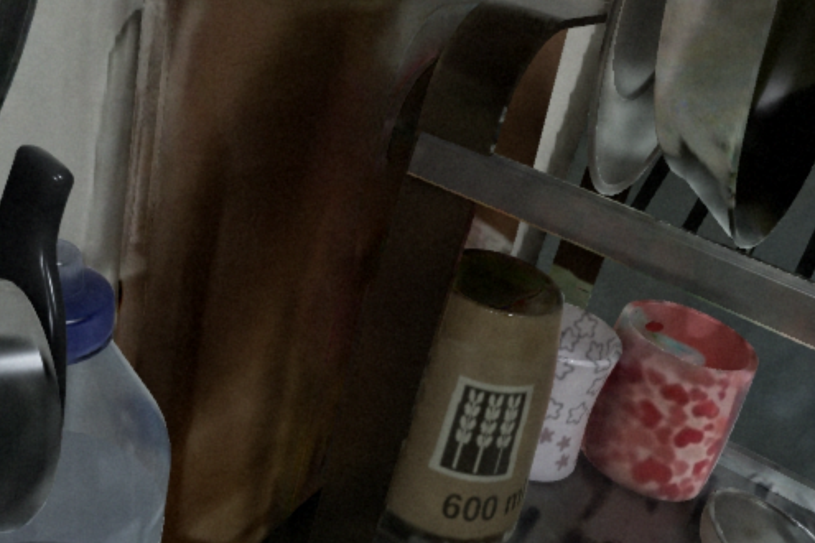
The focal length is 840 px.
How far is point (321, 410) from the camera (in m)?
0.429
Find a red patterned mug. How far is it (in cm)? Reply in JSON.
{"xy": [682, 433], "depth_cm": 45.4}
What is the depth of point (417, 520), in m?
0.397
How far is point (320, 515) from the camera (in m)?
0.394
